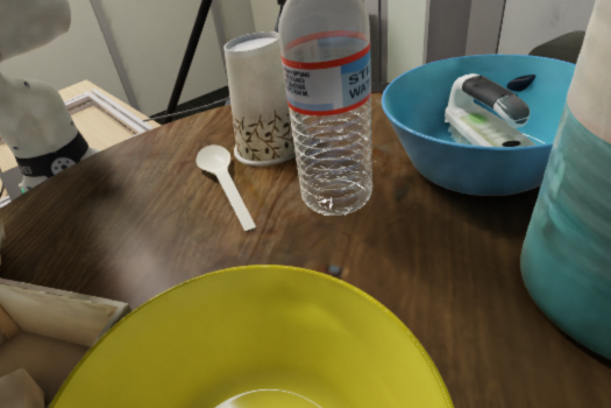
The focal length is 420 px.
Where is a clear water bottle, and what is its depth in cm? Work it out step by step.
Pixel: (339, 96)
Endpoints: (286, 93), (371, 90)
Span in the image = √((371 − 286)² + (93 − 90)²) = 85 px
Real span ≈ 6.1 cm
Depth = focal length × real span / span in the image = 420 × 6.1 / 85 = 30.1 cm
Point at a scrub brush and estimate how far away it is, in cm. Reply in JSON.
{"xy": [469, 114], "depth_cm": 39.2}
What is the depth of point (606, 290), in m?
0.21
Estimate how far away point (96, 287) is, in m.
0.35
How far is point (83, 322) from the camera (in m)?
0.27
